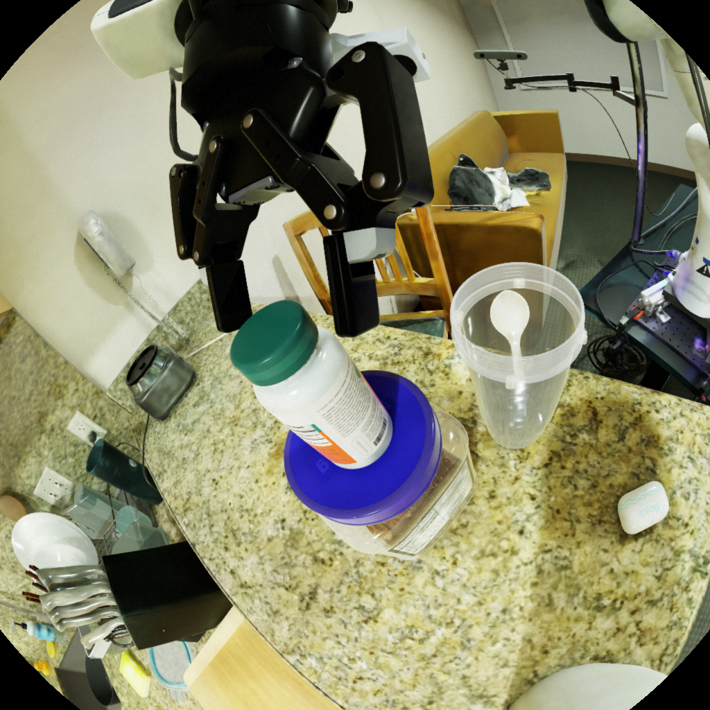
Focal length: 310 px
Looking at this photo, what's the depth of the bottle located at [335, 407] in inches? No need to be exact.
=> ~6 in
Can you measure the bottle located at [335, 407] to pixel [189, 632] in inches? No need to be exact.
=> ~21 in
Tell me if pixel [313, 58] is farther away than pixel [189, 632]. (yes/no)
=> no
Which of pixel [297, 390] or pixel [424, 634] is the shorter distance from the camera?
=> pixel [297, 390]
